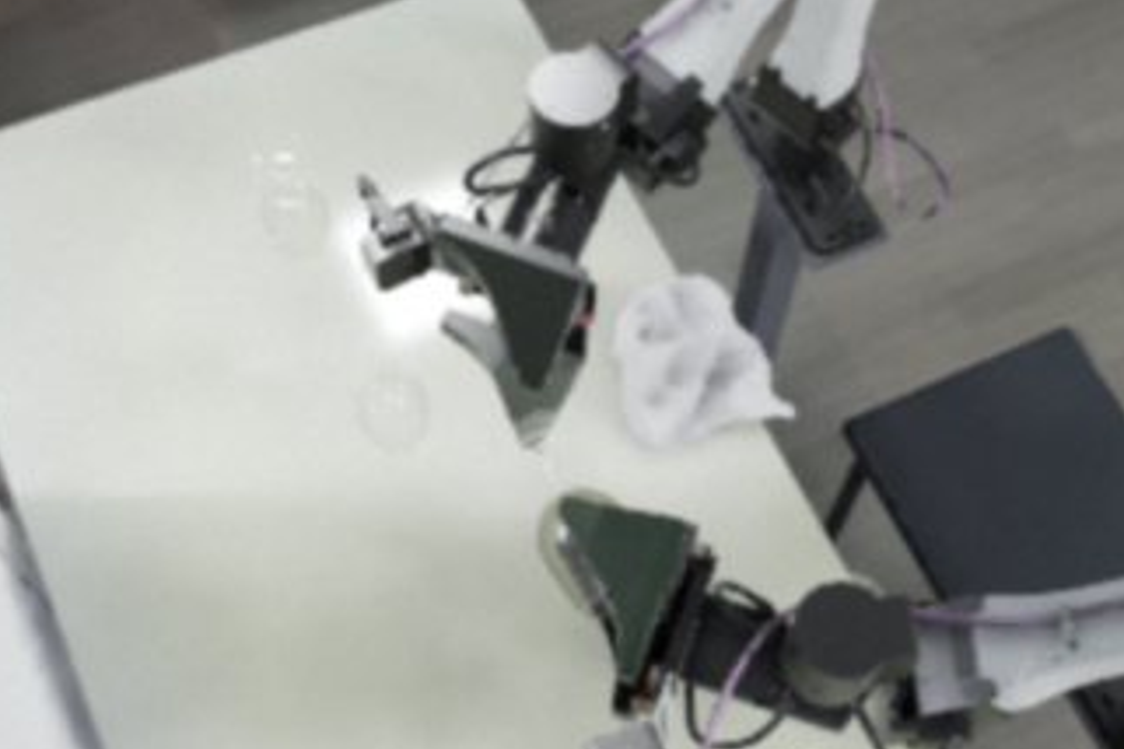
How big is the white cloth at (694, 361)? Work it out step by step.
Physical size ≈ 13.1 cm
Edges: (672, 276), (712, 426)
Size in pixels = sqrt((712 - 672)^2 + (426 - 276)^2) = 155 px
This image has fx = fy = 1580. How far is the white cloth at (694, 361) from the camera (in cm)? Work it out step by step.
Distance = focal length * physical size / size in pixels = 1580 * 13.1 / 155 = 133.5 cm
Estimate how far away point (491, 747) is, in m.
1.216
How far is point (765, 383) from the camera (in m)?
1.361
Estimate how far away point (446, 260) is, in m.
1.026
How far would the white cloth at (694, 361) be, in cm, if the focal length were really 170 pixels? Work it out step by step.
Distance = focal length * physical size / size in pixels = 170 * 13.1 / 155 = 14.4 cm
